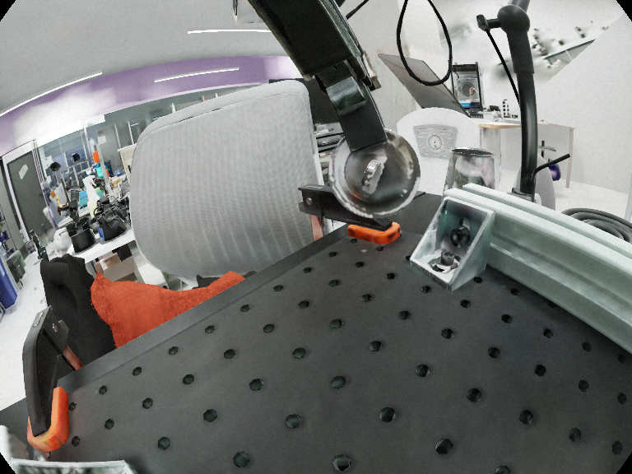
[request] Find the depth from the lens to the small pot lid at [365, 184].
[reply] 13.4 cm
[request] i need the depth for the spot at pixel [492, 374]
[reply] 8.3 cm
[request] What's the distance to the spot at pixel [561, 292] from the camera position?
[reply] 9.6 cm
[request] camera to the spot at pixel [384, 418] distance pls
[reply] 8.7 cm
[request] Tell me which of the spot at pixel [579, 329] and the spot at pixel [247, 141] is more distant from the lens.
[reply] the spot at pixel [247, 141]
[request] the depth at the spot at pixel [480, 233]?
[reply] 13.1 cm
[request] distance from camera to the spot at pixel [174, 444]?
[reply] 7.2 cm
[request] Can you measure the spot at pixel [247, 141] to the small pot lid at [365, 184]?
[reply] 43.8 cm
